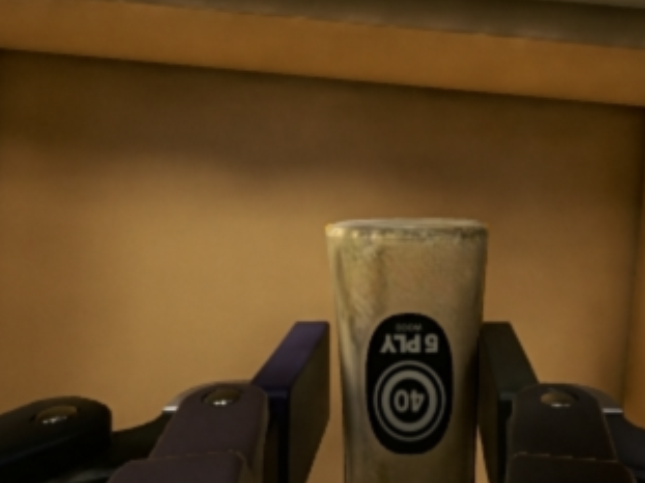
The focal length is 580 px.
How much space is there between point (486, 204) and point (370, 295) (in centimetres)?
21.8

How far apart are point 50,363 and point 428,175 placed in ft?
0.76

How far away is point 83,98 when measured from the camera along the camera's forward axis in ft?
1.11

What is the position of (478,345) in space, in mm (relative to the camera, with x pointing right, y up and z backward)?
(32, -21, -116)

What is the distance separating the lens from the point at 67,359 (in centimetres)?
36.2

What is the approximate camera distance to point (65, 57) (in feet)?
1.10

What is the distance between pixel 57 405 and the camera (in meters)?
0.09

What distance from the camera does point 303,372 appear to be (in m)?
0.10

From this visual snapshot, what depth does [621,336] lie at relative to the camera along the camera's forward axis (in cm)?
30.8

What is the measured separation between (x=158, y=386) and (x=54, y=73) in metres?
0.18

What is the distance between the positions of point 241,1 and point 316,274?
185mm

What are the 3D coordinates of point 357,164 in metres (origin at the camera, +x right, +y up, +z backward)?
(0.021, 0.043, -0.318)

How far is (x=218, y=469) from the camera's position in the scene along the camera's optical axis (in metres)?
0.06

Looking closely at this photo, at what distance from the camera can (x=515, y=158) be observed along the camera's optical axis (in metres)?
0.30

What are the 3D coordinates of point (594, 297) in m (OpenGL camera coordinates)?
(0.153, -0.032, -0.307)

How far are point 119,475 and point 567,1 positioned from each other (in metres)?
0.16

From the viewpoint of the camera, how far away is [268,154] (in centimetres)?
32.6

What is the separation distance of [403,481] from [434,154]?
0.731 ft
